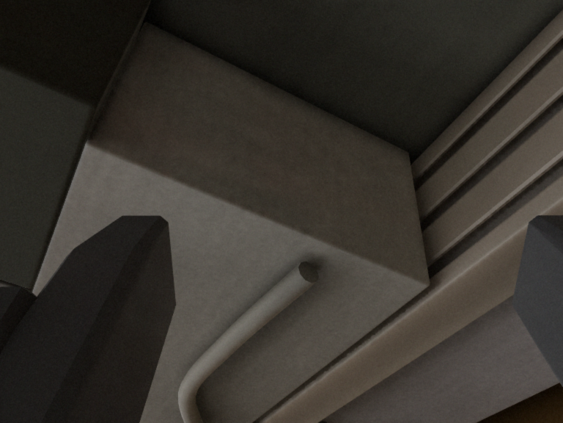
<question>Quick sanity check: the spot at column 36, row 156 more than 30 centimeters out from the camera?</question>
<answer>no</answer>
<question>How far does the spot at column 342, row 56 lie from the point of view of this shot?</question>
<answer>20.2 centimeters</answer>
<question>I wonder if the spot at column 138, row 158 is further away from the camera than the spot at column 454, row 34.</question>
<answer>no</answer>
<question>What's the range from the camera to the spot at column 204, row 172?</question>
<answer>16.2 centimeters</answer>
<question>Which one is more distant from the lens: the spot at column 31, row 175 or the spot at column 405, row 189?</question>
<answer>the spot at column 405, row 189</answer>
<question>how far away is the spot at column 204, row 172 from the spot at column 454, row 34</question>
<answer>10.3 centimeters</answer>
